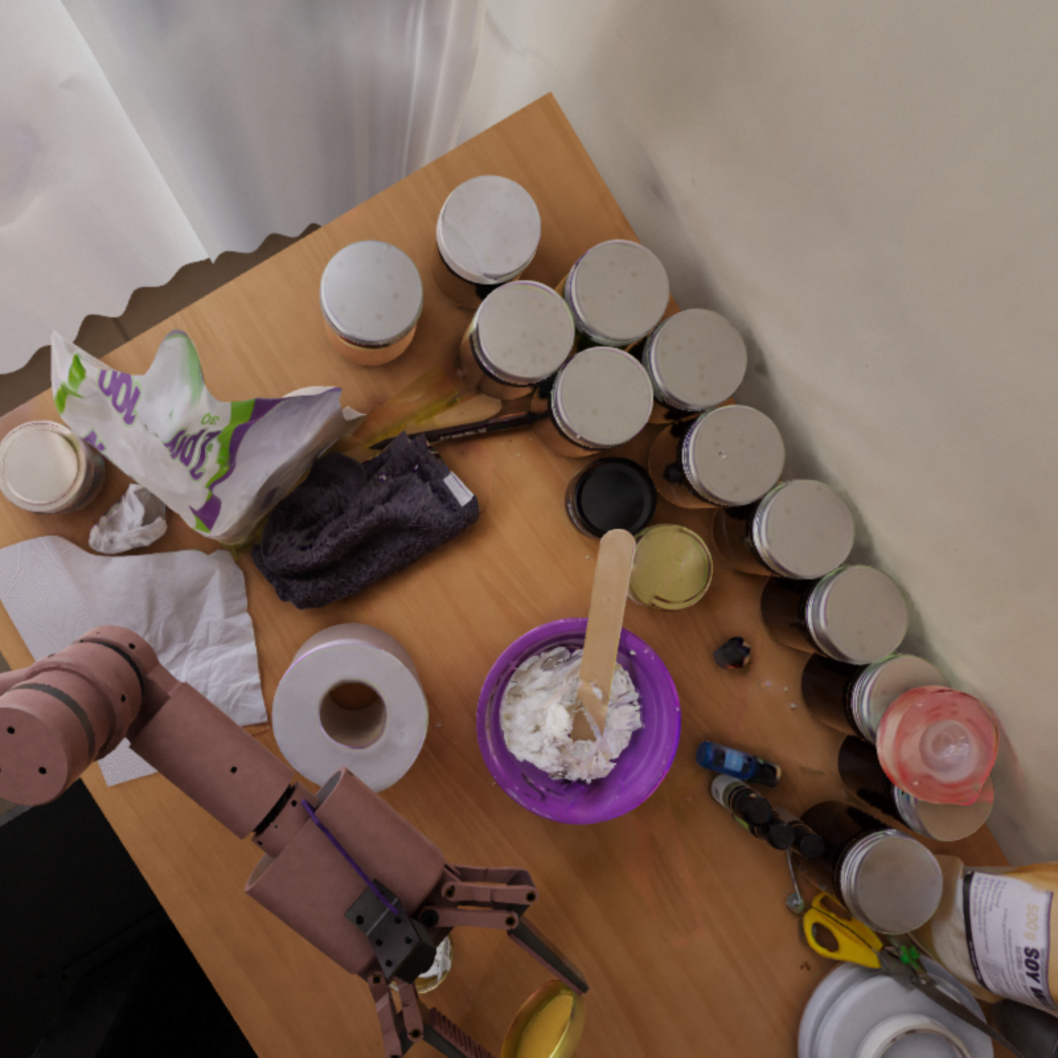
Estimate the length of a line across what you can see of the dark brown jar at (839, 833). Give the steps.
Actual span ≈ 7.2 cm
Opposite edges: (811, 882), (856, 806)
Span in the image = √((856 - 811)² + (882 - 806)²) = 88 px
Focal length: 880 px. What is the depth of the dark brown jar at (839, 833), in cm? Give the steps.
Distance = focal length · actual span / span in the image = 880 · 7.2 / 88 = 72.0 cm
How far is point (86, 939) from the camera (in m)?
1.14
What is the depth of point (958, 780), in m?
0.64
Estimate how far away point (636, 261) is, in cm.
64.5
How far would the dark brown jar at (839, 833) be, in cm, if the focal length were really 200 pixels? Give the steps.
Distance = focal length · actual span / span in the image = 200 · 7.2 / 88 = 16.4 cm
